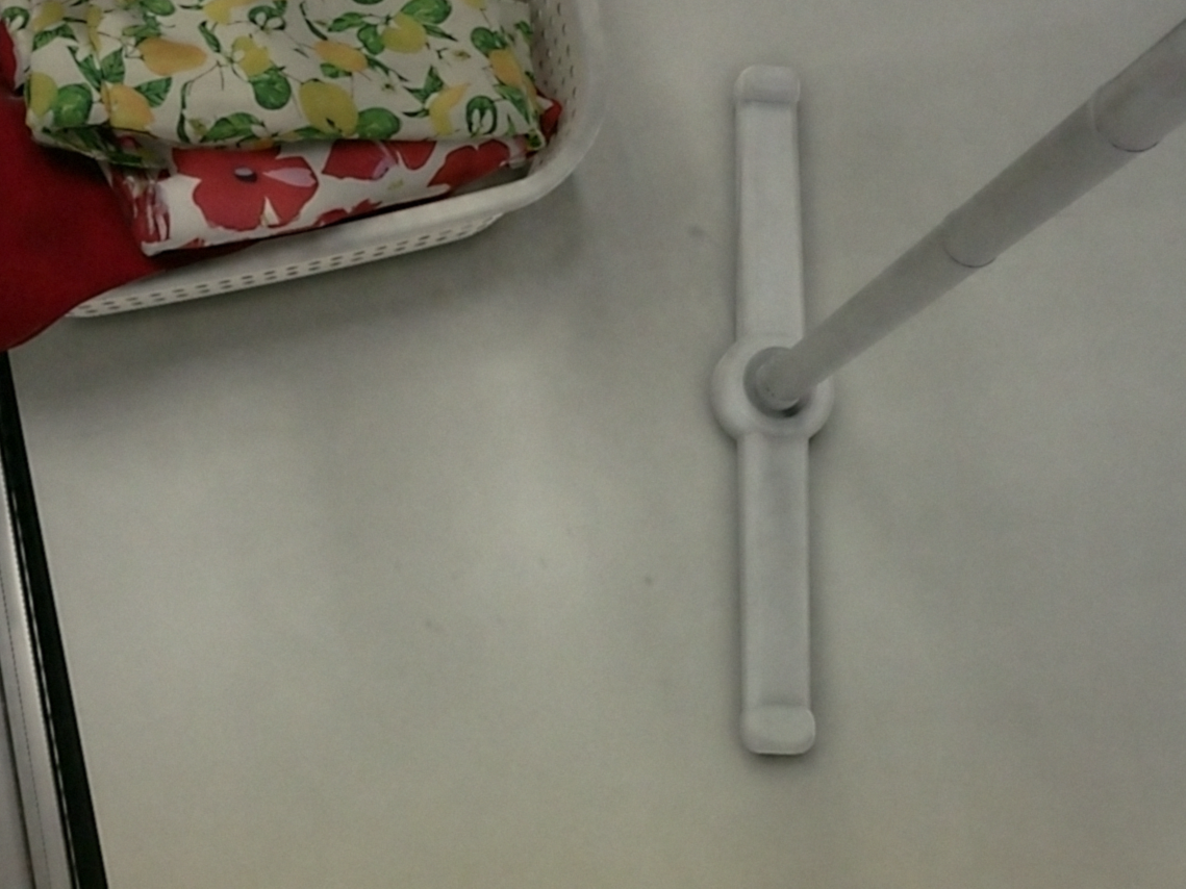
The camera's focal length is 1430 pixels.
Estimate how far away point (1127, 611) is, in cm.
74.4
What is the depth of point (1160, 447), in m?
0.770
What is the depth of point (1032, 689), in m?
0.728
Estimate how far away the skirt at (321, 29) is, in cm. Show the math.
Real size ≈ 26.0 cm
Edges: (7, 29), (531, 29)
Size in pixels = 531 - 7 = 524 px
Distance from the camera = focal length * real size / size in pixels = 1430 * 26.0 / 524 = 71.0 cm
